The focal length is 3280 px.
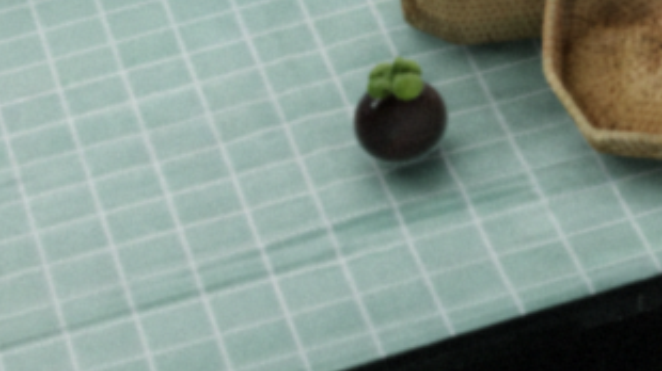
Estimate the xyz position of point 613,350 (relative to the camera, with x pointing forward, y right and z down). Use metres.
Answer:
(2.982, 0.257, 0.150)

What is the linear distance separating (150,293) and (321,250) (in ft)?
0.381

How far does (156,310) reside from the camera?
214.9 cm

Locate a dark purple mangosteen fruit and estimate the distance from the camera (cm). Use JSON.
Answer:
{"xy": [393, 126], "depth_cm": 218.9}

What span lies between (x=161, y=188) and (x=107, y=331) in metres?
0.146

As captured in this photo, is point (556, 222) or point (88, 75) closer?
point (556, 222)

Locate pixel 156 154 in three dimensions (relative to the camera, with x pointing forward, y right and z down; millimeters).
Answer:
(2279, -121, -21)

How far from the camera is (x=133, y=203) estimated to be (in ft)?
7.349

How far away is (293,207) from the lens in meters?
2.208

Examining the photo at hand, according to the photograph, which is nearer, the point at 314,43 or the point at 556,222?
the point at 556,222

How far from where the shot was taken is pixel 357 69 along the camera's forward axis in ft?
7.605

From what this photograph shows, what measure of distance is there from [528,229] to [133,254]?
0.266 m

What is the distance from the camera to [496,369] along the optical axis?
2.960 m

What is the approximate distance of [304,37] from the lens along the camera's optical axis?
2361 mm

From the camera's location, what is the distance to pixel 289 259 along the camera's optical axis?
2167 millimetres

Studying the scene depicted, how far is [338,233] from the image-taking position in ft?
7.145

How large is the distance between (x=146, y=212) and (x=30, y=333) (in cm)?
13.5

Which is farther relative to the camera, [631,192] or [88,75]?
[88,75]
